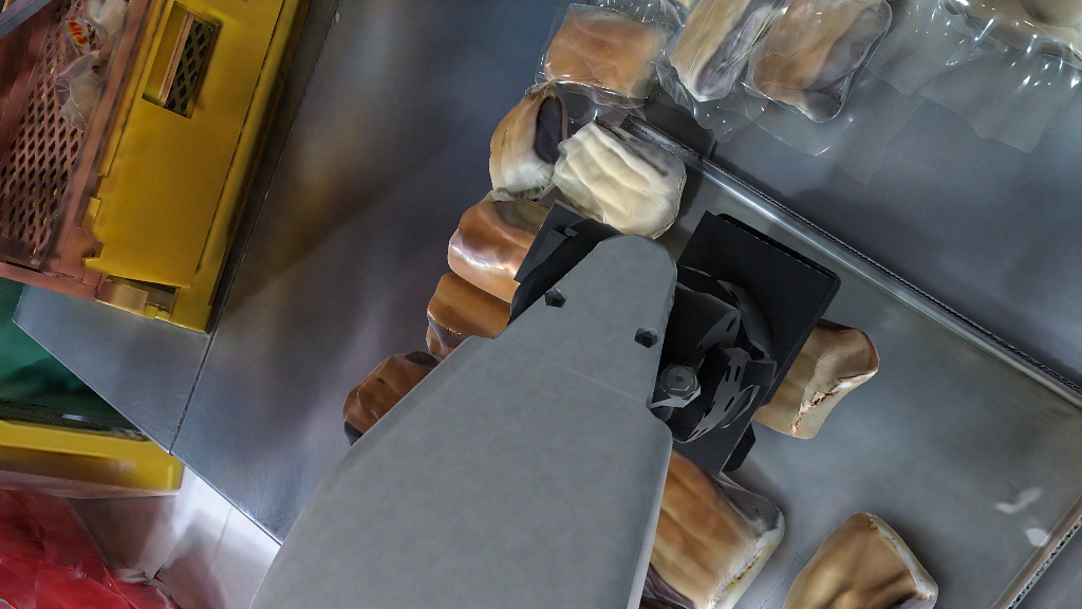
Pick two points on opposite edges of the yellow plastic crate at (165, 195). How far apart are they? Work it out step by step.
Physical span ≈ 17.7 cm
Opposite edges: (110, 121), (258, 168)
Apparent span = √((258 − 110)² + (168 − 121)²) = 155 px
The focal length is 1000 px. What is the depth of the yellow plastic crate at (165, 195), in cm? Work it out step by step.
Distance from the camera = focal length × physical span ÷ apparent span = 1000 × 17.7 ÷ 155 = 114.2 cm
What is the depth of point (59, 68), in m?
1.362
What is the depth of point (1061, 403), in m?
0.524
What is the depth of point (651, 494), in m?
0.270
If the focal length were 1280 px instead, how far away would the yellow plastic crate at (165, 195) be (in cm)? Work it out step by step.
Distance from the camera = focal length × physical span ÷ apparent span = 1280 × 17.7 ÷ 155 = 146.2 cm
